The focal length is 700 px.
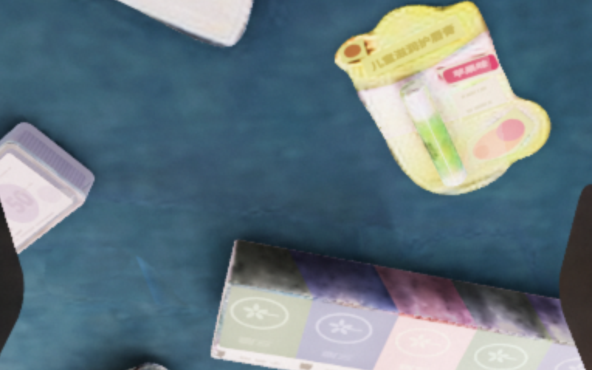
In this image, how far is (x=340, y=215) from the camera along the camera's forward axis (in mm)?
458

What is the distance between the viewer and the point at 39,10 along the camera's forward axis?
0.381 m

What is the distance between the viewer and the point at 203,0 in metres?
0.358

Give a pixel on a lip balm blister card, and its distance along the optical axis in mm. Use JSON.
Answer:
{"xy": [439, 143], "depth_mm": 398}

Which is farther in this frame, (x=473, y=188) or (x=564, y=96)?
(x=473, y=188)

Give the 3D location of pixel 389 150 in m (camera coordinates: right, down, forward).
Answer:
(0.058, -0.021, 0.425)

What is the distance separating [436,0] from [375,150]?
0.332 feet

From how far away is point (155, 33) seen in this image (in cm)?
38.5

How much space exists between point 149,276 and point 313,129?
0.173 metres

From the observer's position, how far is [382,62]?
1.266ft

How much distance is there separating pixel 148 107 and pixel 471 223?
219 millimetres

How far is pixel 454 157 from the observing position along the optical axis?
1.332 ft

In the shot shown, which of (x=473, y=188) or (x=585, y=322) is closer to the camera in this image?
(x=585, y=322)

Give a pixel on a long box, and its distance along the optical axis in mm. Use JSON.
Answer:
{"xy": [346, 339], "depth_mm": 470}

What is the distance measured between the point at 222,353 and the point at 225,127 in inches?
6.43

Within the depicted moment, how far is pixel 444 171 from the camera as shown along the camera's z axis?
410 mm

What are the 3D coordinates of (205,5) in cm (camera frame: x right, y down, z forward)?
(-4.7, -9.3, 36.0)

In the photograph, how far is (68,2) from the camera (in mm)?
377
